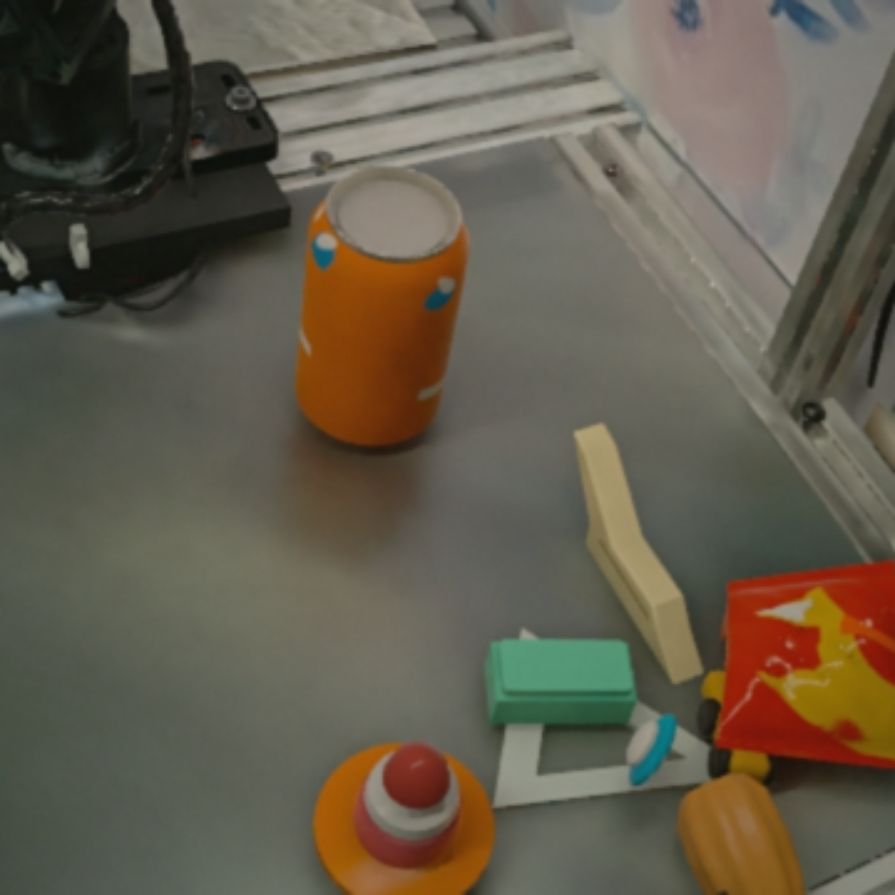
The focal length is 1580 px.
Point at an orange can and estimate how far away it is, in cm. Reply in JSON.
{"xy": [374, 302], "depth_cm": 62.8}
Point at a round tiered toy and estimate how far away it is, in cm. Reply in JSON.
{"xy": [423, 844], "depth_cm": 55.2}
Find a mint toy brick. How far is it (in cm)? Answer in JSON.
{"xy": [550, 667], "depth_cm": 61.6}
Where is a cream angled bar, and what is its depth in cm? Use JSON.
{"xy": [627, 575], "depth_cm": 66.2}
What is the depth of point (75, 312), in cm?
72.1
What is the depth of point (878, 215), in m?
0.674
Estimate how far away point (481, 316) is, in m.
0.770
